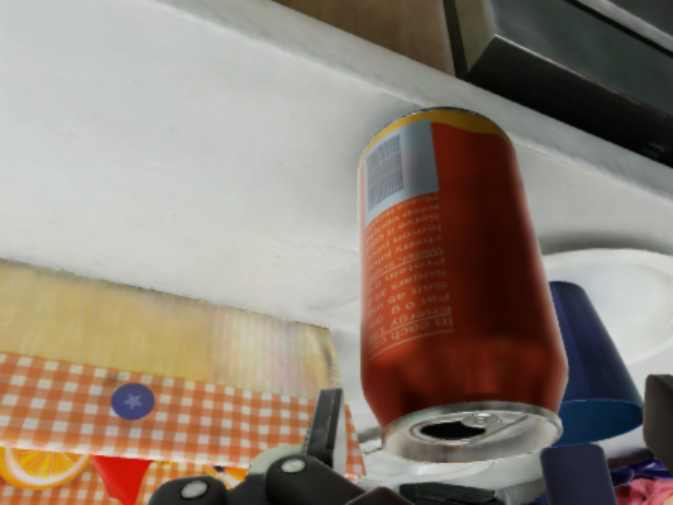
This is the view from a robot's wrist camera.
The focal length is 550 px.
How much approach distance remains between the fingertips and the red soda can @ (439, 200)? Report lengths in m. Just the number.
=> 0.020
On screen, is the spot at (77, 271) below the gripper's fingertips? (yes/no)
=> no
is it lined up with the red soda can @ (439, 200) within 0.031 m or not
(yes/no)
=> no
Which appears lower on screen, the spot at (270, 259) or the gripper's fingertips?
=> the gripper's fingertips
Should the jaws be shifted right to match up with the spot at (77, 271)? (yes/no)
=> no
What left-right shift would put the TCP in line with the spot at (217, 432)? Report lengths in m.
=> left: 0.114
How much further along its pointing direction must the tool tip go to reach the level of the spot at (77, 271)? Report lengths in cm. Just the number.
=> 13.5
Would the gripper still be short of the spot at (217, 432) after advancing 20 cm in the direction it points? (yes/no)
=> no
